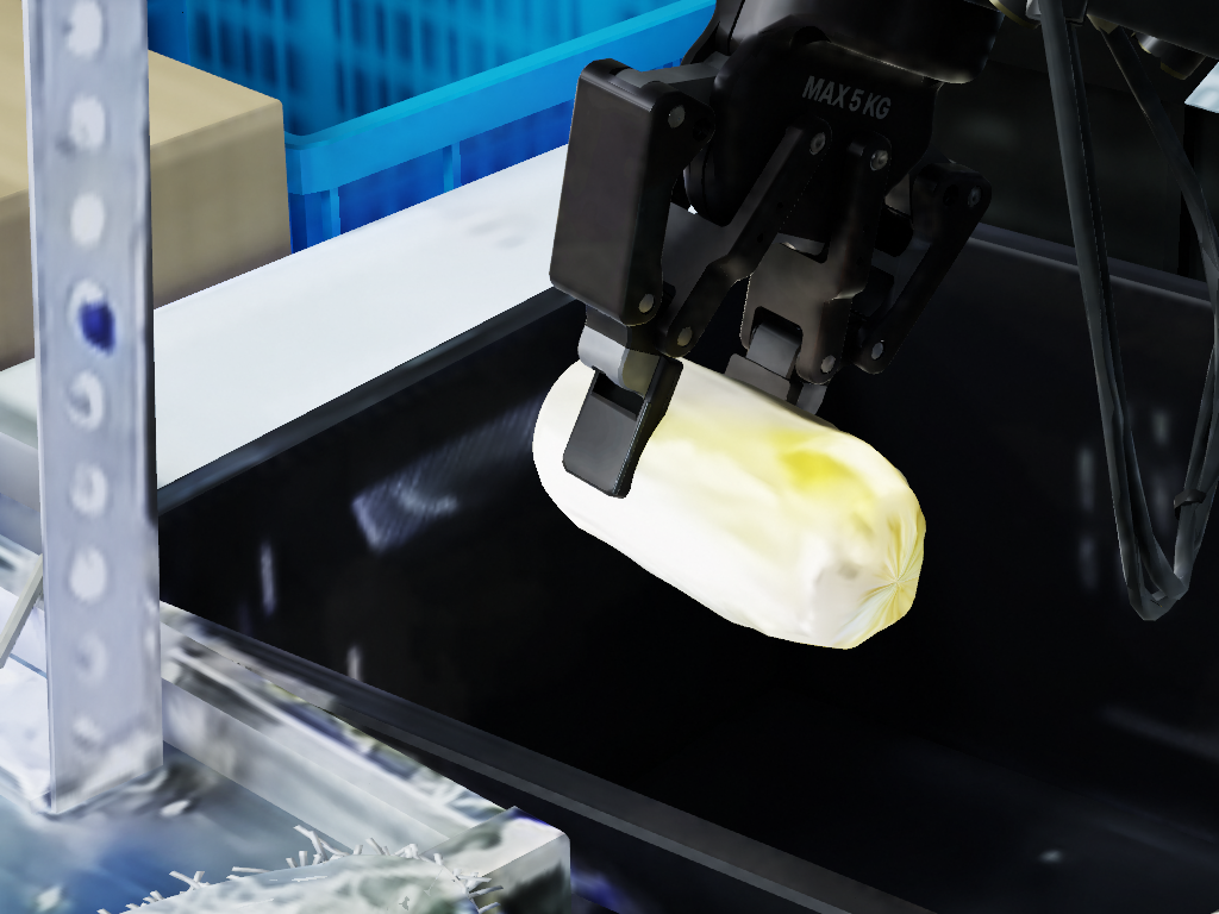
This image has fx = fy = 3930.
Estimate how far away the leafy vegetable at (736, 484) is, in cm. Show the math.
True span ~ 5.4 cm
Edge pixels: (683, 592), (780, 398)
Apparent span = sqrt((780 - 683)**2 + (592 - 398)**2) = 217 px
Depth = focal length * true span / apparent span = 3930 * 5.4 / 217 = 97.8 cm
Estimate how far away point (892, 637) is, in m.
1.457
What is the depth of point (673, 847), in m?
1.015
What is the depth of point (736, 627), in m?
1.467
